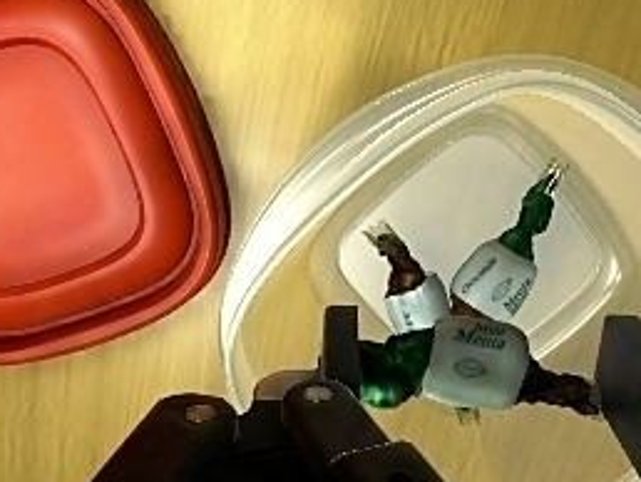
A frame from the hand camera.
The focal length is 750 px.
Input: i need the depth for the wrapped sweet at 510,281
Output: 21.1 cm.
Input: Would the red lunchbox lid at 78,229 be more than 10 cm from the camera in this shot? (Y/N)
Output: Y.
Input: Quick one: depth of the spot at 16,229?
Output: 22.8 cm.
